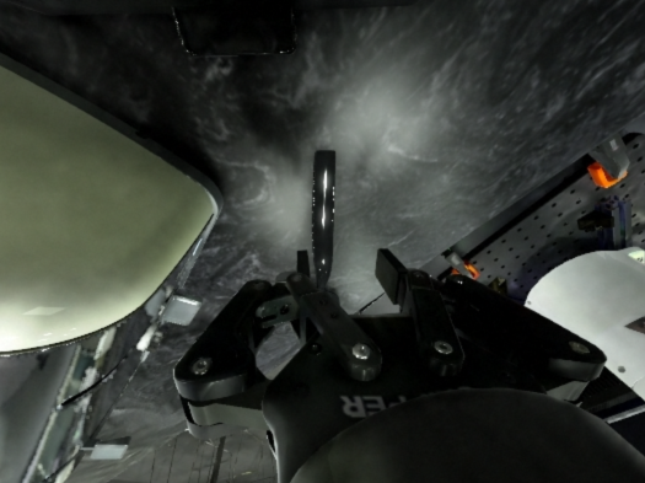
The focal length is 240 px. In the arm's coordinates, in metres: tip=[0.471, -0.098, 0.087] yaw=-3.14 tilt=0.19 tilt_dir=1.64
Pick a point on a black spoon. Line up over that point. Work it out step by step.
Black spoon: at (320, 187)
Spot straight below the gripper: (326, 213)
Gap right in the image ~ -0.008 m
Gap up in the image ~ 0.025 m
Image right, in the arm's axes = (cos(yaw), sin(yaw)) = (cos(-3.14), sin(-3.14)) = (-1.000, -0.002)
Image up, in the arm's axes = (-sin(yaw), cos(yaw)) = (0.002, -1.000)
Move = gap right * image right + gap up * image up = -0.008 * (-1.000, -0.002) + 0.025 * (0.002, -1.000) = (0.008, -0.025) m
Target = tip + move = (0.471, -0.098) + (0.008, -0.025) = (0.479, -0.123) m
Distance to move = sqrt(0.008**2 + (-0.025)**2) = 0.026 m
Lined up before the move (within 0.02 m)? 0.026 >= 0.02, so no
